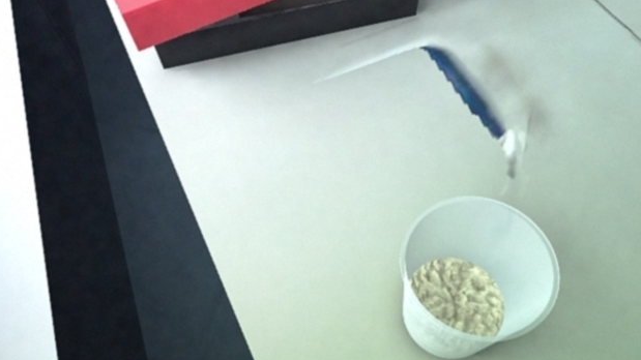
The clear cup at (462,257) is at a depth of 35.0cm.
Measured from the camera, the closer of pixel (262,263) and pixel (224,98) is pixel (262,263).
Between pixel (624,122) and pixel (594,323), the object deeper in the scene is pixel (624,122).
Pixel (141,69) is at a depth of 47.6cm.
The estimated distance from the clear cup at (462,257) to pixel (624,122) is 19.0cm.
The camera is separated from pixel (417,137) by 42.9cm.
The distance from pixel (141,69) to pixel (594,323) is 40.8cm.
